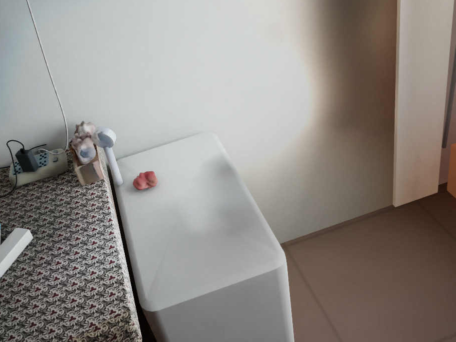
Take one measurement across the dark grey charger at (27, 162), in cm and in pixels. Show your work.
True size ≈ 8.0 cm
Opposite edges: (20, 148), (32, 171)
Apparent size = √((32 − 20)² + (171 − 148)²) = 26 px
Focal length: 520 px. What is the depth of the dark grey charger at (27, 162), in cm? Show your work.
Depth = focal length × true size / apparent size = 520 × 8.0 / 26 = 160.0 cm
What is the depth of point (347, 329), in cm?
179.0
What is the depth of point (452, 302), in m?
1.795
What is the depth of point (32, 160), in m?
1.526
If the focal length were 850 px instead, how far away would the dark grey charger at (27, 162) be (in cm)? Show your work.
Depth = focal length × true size / apparent size = 850 × 8.0 / 26 = 261.5 cm
